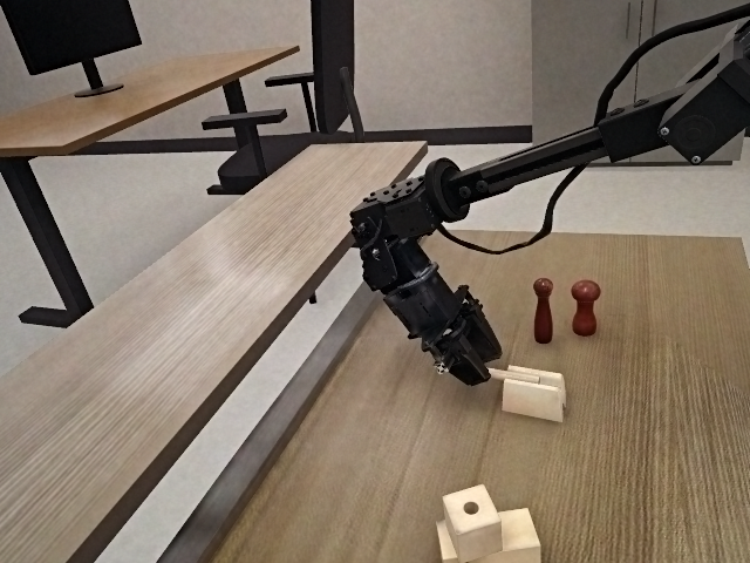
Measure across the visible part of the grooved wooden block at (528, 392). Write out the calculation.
Physical span: about 5.4 cm
Opposite edges: (504, 388), (565, 398)
Span in the image = sqrt((565 - 504)^2 + (398 - 388)^2) = 62 px
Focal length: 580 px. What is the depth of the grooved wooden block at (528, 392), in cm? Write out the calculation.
Distance from the camera = focal length * physical span / span in the image = 580 * 5.4 / 62 = 50.5 cm
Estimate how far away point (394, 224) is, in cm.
44.3
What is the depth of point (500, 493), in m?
0.446
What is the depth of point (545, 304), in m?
0.574
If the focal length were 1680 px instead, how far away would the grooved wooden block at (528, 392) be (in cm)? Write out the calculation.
Distance from the camera = focal length * physical span / span in the image = 1680 * 5.4 / 62 = 146.3 cm
